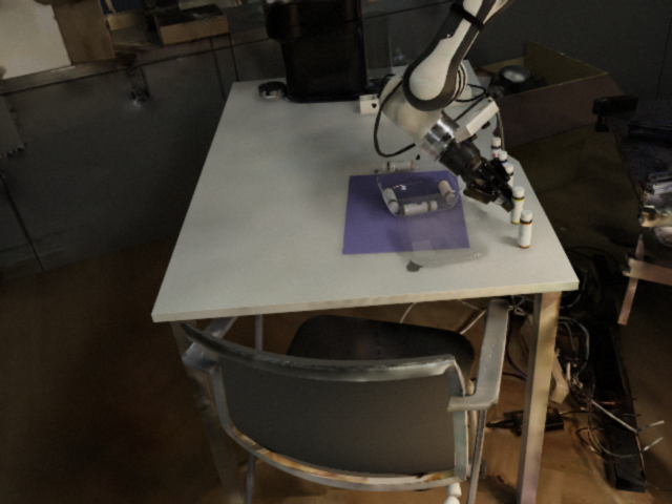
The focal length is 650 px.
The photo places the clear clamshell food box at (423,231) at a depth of 4.3 ft.
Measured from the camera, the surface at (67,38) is 7.6 ft away.
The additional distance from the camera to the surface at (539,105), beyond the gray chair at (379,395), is 4.4 ft.
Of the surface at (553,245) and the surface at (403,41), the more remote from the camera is the surface at (403,41).
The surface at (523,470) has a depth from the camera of 5.0 ft.
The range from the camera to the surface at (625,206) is 8.8 ft.
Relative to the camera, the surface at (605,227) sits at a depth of 8.5 ft.
